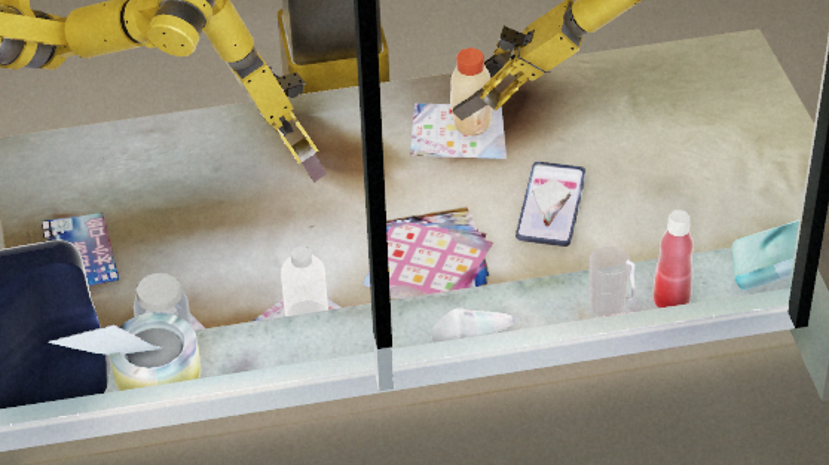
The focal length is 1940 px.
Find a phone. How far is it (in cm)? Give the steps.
Position in the image: (526, 229)
Opposite edges: (524, 197), (577, 209)
Size in the image = sqrt((577 - 524)^2 + (209 - 197)^2) = 54 px
Real size ≈ 7.8 cm
Depth = focal length * real size / size in the image = 1940 * 7.8 / 54 = 280.2 cm
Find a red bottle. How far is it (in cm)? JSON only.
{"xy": [679, 259], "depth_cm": 234.1}
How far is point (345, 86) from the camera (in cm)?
307.7
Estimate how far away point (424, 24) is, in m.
4.294
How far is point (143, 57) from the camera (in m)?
4.251
